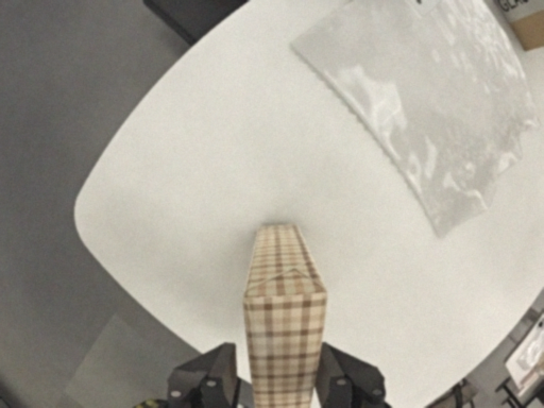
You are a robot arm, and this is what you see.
How big is the depth gap between the surface at [124, 266] and the surface at [327, 378]? 0.110 metres
distance from camera to the bigger plaid box at [288, 318]? 0.079 metres
Identify whichever of the surface at [70, 242] and the surface at [157, 190] lies farther from the camera. The surface at [70, 242]
Out of the surface at [140, 282] and the surface at [350, 112], which one is the farther away? The surface at [140, 282]
Please tell me the depth of the clear bubble wrap at [464, 111] as seen from the camera. 0.156 metres
